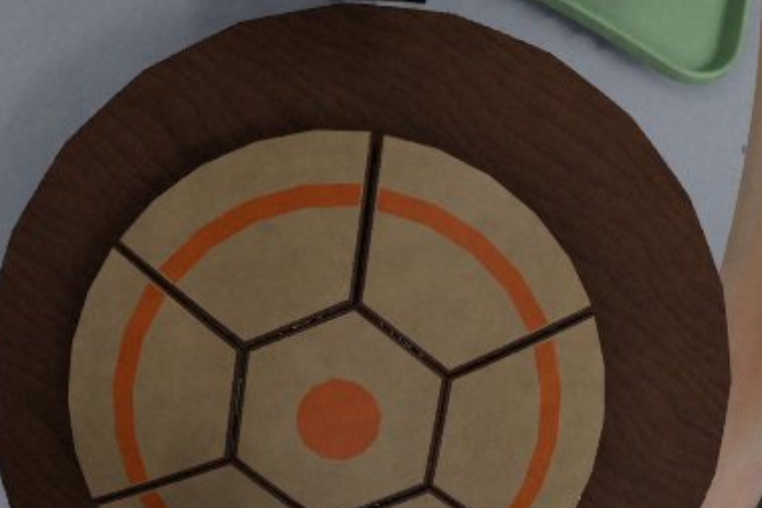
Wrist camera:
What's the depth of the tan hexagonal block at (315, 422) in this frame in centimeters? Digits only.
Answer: 11.3
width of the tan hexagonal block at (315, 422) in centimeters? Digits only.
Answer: 5.0
